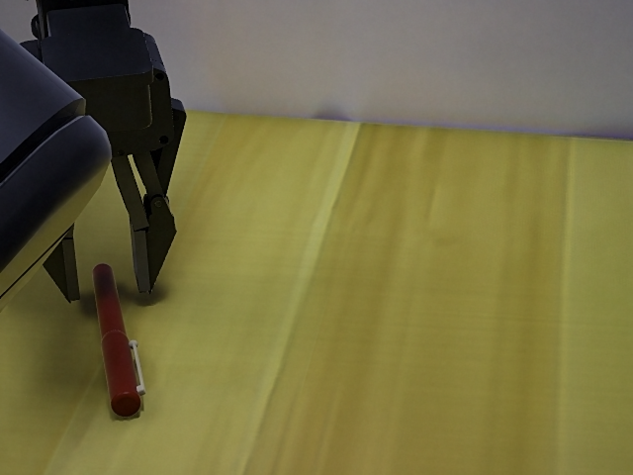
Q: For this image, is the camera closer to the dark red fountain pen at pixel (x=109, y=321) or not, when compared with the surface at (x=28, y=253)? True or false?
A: False
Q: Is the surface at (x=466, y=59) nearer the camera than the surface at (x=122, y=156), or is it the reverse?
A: The surface at (x=122, y=156)
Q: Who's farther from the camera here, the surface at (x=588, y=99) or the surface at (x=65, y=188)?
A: The surface at (x=588, y=99)
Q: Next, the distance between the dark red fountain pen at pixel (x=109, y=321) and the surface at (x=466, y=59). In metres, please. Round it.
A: 0.34 metres
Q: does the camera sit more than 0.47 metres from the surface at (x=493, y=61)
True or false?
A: True
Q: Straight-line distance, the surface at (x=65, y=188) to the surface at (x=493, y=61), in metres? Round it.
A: 0.81 metres
